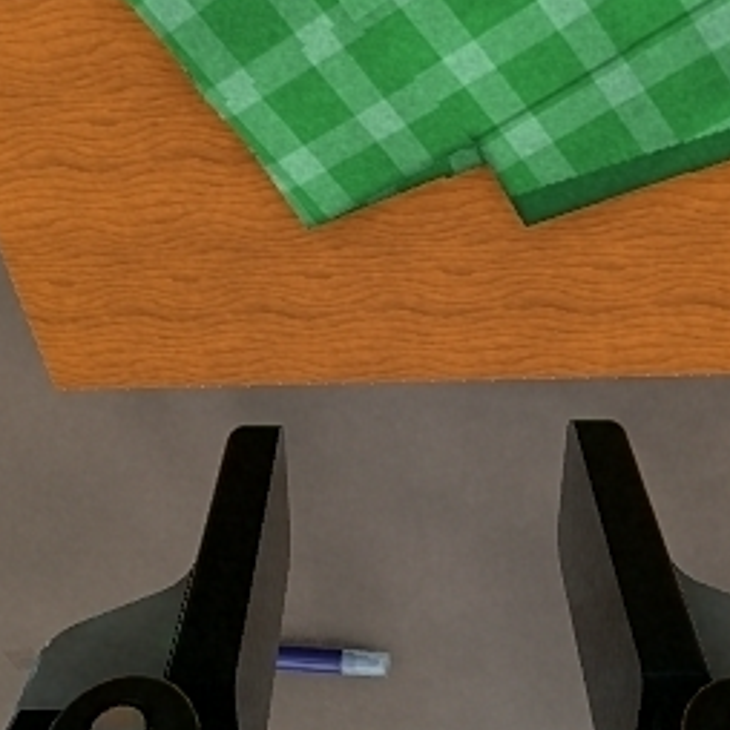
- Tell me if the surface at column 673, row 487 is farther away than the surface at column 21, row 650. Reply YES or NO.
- NO
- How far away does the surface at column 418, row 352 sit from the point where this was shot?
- 17.3 inches
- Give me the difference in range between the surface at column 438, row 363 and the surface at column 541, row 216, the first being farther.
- 2.4 inches
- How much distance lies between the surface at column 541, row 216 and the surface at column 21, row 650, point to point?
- 25.1 inches
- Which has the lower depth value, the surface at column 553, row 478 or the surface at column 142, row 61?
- the surface at column 142, row 61
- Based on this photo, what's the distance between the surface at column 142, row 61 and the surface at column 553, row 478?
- 14.3 inches
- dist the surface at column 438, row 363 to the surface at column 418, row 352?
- 0.4 inches
